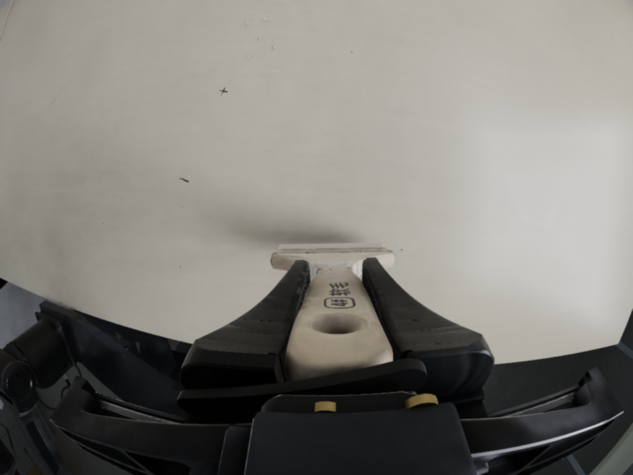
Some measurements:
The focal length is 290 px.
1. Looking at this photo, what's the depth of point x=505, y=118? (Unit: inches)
The camera is 10.2 in from point x=505, y=118.
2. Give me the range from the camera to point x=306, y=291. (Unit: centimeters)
It's 10.6 cm away.
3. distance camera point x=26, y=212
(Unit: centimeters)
That's 32.8 cm.
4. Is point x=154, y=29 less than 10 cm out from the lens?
No
